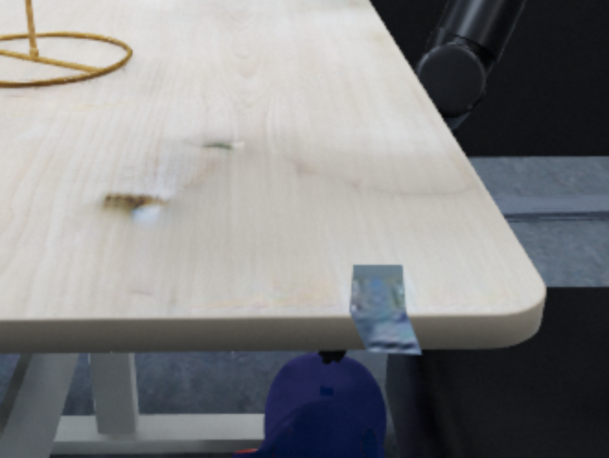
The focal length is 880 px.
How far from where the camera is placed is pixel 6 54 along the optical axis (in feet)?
2.353

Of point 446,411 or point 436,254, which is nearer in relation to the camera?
point 436,254

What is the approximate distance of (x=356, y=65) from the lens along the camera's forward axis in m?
0.709

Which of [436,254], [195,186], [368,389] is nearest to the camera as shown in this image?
[436,254]

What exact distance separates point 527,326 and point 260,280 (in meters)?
0.115

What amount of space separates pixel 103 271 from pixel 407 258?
13.9 cm

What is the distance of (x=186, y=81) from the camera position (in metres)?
0.662

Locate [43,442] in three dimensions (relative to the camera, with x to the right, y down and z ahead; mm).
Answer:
(-238, 194, 784)

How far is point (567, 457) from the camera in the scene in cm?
85.0

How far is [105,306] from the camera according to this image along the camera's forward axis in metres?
0.366

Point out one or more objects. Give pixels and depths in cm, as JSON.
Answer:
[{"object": "gold wire stand", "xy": [126, 59], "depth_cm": 69.6}]

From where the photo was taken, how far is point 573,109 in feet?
7.336

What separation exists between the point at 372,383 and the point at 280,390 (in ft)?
0.369

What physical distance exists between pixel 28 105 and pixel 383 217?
11.35 inches

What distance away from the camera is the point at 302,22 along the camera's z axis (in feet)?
2.752

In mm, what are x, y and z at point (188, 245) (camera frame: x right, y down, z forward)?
(-55, 8, 418)

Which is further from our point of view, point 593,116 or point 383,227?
point 593,116

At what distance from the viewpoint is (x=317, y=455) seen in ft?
3.960
